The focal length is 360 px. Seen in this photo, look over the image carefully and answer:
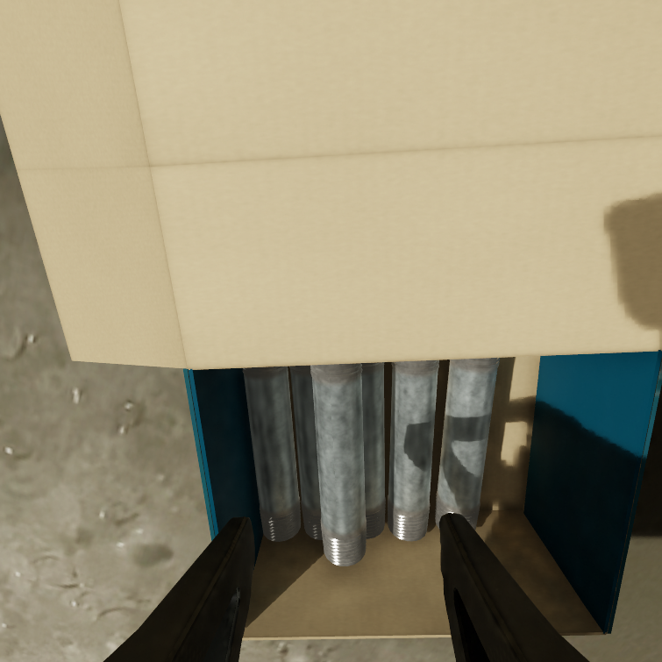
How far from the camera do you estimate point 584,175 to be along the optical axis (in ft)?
0.29

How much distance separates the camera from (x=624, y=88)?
0.270 ft

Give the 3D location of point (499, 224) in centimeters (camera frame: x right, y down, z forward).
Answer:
(4.2, -2.7, 9.2)

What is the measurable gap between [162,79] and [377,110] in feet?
0.16

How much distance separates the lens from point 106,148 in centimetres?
8.6

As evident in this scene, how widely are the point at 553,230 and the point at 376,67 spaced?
5.8 cm

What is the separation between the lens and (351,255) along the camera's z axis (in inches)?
3.72

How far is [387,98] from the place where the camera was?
8.4 cm

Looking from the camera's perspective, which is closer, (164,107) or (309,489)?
(164,107)

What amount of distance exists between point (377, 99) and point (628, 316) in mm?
87

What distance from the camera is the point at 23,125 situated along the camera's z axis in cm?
8.1

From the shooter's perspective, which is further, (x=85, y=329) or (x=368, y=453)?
(x=368, y=453)

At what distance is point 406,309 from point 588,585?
132 mm

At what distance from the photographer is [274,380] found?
151mm

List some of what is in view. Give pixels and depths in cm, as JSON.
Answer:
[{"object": "silver pipe", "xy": [284, 527], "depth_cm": 16.9}]

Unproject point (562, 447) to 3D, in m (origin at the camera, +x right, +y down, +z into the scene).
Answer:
(0.094, 0.047, 0.147)

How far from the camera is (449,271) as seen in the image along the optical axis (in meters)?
0.10
